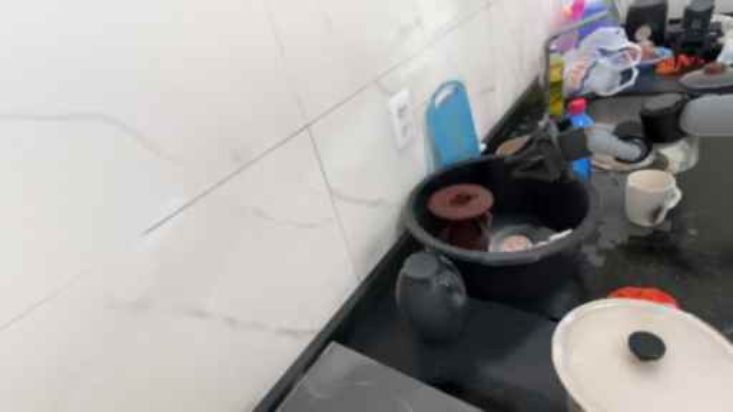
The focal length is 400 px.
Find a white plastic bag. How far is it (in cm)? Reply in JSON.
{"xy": [600, 77], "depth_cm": 143.1}
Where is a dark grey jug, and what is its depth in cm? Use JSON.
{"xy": [431, 302], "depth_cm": 66.6}
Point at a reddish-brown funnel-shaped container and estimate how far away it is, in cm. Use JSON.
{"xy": [467, 225], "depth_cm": 84.5}
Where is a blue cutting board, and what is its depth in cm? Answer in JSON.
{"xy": [454, 116], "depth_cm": 102.5}
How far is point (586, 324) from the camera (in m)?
0.50
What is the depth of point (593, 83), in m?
1.44
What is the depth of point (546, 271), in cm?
73.4
